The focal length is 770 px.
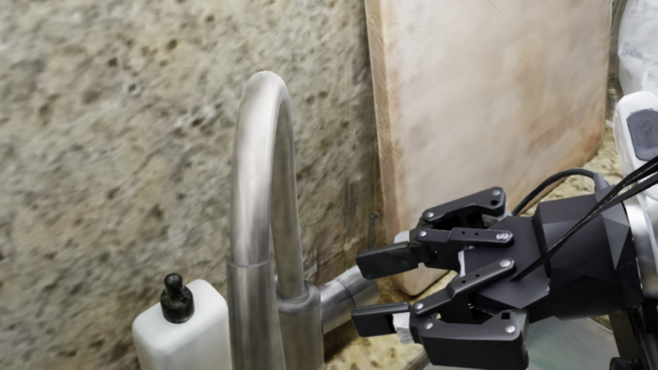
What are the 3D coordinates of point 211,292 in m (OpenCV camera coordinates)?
(-0.086, 0.079, 0.564)

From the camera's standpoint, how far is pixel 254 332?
407mm

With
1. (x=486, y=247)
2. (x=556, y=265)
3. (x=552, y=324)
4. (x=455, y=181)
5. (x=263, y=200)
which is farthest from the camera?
(x=552, y=324)

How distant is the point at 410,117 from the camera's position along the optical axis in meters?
0.694

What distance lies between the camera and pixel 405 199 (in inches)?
28.65

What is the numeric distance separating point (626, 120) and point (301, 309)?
12.67 inches

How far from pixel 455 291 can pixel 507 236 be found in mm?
53

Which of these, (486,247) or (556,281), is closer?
(556,281)

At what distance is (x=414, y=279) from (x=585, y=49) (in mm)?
335

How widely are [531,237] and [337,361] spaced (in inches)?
12.26

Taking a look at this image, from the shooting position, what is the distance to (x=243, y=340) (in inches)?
16.09

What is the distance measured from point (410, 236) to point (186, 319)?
168mm

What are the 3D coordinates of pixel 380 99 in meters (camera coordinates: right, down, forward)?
(0.045, -0.074, 0.674)

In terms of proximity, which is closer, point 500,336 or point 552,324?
point 500,336

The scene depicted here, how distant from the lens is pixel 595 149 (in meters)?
0.975

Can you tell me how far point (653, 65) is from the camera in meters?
0.976

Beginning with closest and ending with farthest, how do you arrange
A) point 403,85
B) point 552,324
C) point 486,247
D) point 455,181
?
1. point 486,247
2. point 403,85
3. point 455,181
4. point 552,324

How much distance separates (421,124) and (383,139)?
0.041m

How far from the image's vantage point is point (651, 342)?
474 mm

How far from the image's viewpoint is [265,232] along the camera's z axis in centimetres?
40.3

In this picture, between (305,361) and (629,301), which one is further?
(305,361)

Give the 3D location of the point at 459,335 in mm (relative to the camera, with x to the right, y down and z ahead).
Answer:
(73, 85, 434)

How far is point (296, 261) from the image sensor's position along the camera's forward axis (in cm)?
63.5
